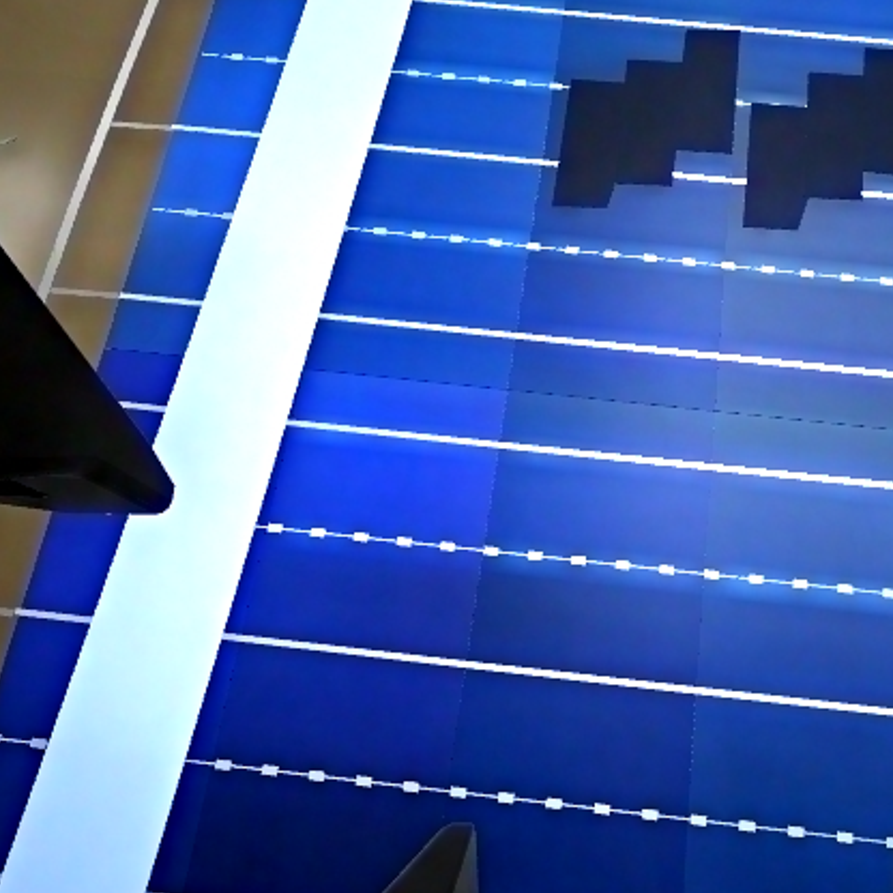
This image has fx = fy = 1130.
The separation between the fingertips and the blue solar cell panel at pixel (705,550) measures 0.07 m.
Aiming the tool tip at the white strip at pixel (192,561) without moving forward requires 0.07 m left and 0.00 m up.
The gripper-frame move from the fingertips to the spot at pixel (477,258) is 0.03 m left, 0.04 m up and 0.10 m forward.
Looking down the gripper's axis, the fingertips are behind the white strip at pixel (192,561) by 0.06 m.
